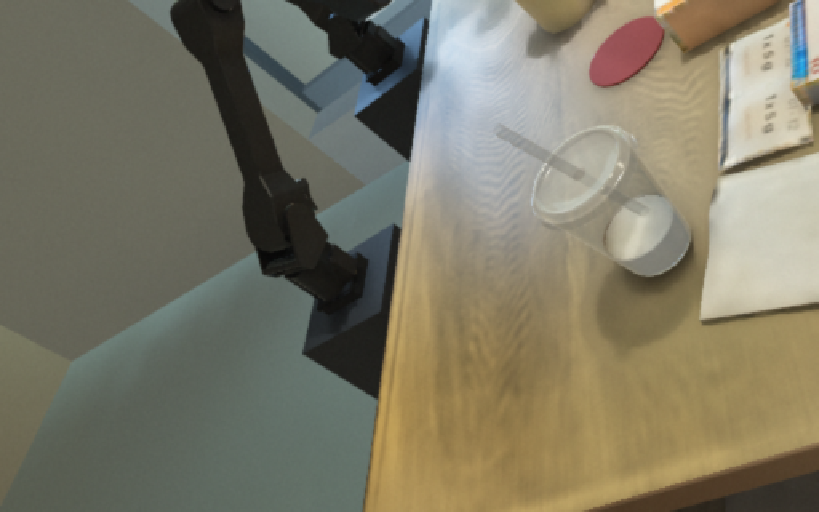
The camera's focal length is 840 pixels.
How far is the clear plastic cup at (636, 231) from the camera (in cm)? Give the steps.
Real size: about 6.5 cm
Endpoints: (609, 259), (669, 198)
Apparent size = sqrt((669 - 609)^2 + (259 - 198)^2) = 86 px
Depth = focal length * real size / apparent size = 840 * 6.5 / 86 = 63.5 cm
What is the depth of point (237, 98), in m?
0.965
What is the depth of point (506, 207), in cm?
88.9
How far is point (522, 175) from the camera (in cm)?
89.9
